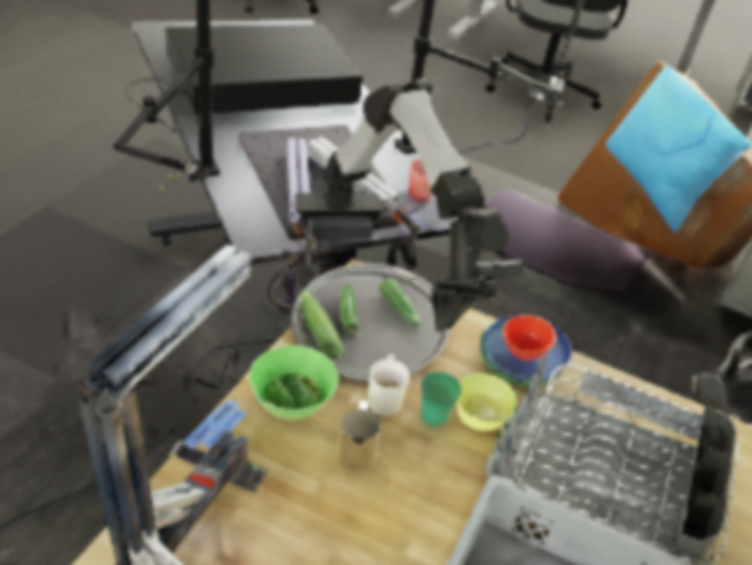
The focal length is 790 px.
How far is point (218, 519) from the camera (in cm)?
127.4
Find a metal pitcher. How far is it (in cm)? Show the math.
Pixel: (366, 434)
Edge pixels: (353, 470), (365, 400)
Apparent size = √((365 - 353)² + (470 - 400)²) = 71 px
True size ≈ 12.1 cm
Distance from the camera = focal length × true size / apparent size = 790 × 12.1 / 71 = 134.6 cm
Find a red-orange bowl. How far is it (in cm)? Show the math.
Pixel: (535, 343)
Edge pixels: (504, 338), (554, 338)
Apparent size = 554 - 504 = 50 px
True size ≈ 10.5 cm
Distance from the camera = focal length × true size / apparent size = 790 × 10.5 / 50 = 165.9 cm
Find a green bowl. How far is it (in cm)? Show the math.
Pixel: (306, 360)
Edge pixels: (249, 382), (337, 382)
Apparent size = 337 - 249 = 88 px
True size ≈ 15.7 cm
Distance from the camera = focal length × true size / apparent size = 790 × 15.7 / 88 = 140.9 cm
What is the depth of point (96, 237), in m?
2.826
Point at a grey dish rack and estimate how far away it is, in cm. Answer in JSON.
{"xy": [632, 401], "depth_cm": 152.3}
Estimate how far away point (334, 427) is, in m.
1.454
